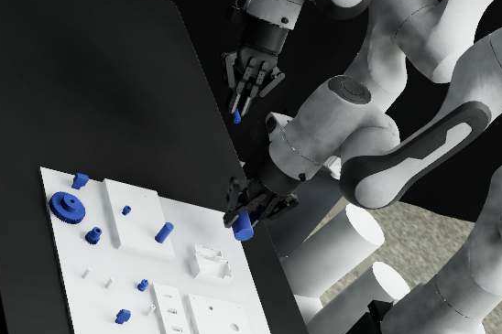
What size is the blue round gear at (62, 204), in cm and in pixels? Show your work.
Physical span ≈ 6.1 cm
Edges: (51, 197), (83, 218)
Apparent span = √((83 − 51)² + (218 − 197)²) = 38 px
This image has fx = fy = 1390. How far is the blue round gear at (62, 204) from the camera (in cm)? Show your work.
Depth = focal length × physical span ÷ apparent span = 1390 × 6.1 ÷ 38 = 223.1 cm
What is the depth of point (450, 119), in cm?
208.3
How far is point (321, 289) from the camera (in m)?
2.777
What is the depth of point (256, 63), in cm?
244.2
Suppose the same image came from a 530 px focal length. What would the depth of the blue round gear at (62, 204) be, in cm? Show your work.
Depth = focal length × physical span ÷ apparent span = 530 × 6.1 ÷ 38 = 85.1 cm
